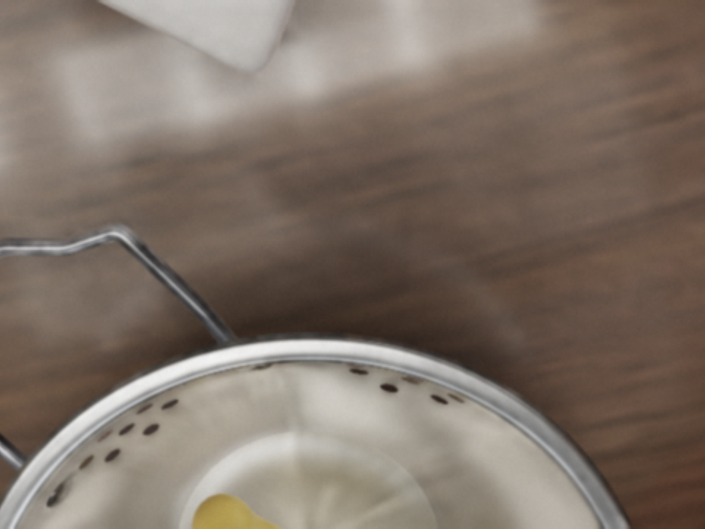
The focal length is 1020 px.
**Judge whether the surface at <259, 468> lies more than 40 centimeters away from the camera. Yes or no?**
No

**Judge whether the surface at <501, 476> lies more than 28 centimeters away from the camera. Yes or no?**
No

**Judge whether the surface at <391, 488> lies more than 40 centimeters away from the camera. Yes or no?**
No

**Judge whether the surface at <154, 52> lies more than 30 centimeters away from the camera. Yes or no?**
No

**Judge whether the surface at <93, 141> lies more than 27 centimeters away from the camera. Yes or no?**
No

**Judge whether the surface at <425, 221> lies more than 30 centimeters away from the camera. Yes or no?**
No

